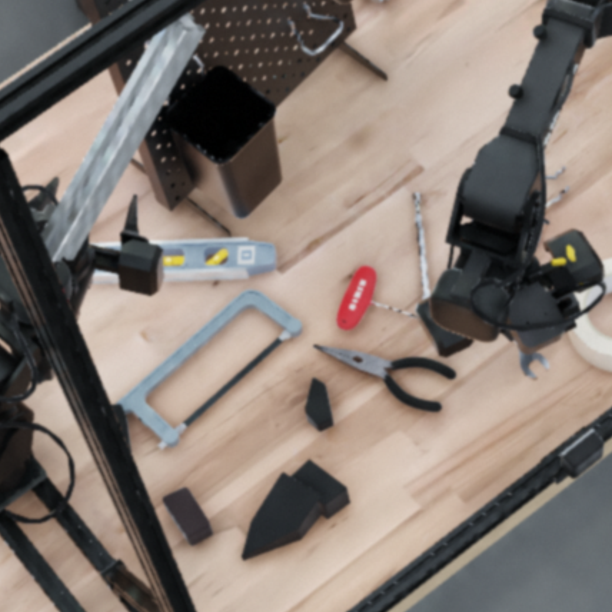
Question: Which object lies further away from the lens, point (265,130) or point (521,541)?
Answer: point (521,541)

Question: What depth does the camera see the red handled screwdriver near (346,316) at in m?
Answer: 2.60 m

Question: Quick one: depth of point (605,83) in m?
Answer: 2.72 m

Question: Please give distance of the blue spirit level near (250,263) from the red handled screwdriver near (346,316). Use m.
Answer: 0.12 m

